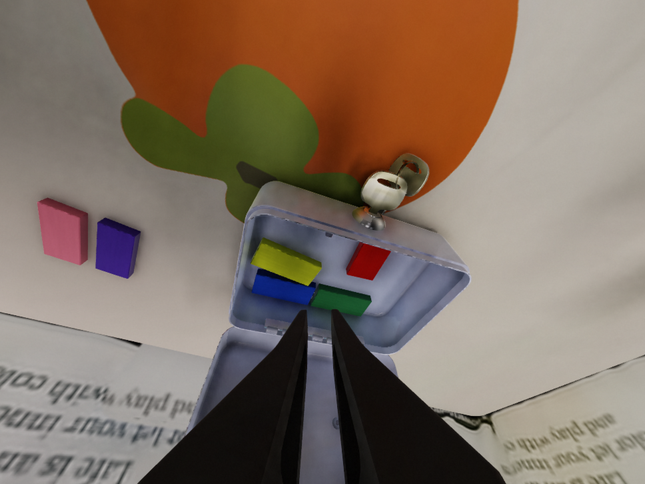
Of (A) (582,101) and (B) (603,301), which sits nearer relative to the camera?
(A) (582,101)

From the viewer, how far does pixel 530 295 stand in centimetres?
19.1

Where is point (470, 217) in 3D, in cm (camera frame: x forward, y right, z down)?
(14.4, 9.7, -1.7)

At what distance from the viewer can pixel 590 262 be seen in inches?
6.68

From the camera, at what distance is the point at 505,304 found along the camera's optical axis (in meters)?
0.20

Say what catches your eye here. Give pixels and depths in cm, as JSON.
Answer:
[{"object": "yellow domino", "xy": [269, 253], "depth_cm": 14.3}, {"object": "green domino", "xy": [346, 305], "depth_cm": 17.6}, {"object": "pink domino", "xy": [70, 239], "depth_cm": 14.0}, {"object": "purple domino", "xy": [121, 246], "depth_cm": 14.4}, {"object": "blue domino", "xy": [282, 289], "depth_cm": 16.3}]

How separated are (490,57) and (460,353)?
0.27m

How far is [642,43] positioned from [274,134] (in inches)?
6.57

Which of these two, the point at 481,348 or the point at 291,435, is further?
the point at 481,348

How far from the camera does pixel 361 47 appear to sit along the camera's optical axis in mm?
94

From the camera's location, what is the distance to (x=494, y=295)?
19.0cm

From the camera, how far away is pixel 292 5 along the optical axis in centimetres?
8.6

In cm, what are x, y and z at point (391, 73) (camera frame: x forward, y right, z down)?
(9.9, 3.1, -7.7)

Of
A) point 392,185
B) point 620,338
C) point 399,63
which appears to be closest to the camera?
point 399,63

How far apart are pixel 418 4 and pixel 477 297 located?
202 millimetres

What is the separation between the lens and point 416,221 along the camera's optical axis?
145 millimetres

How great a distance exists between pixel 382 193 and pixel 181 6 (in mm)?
112

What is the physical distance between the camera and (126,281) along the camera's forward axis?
172mm
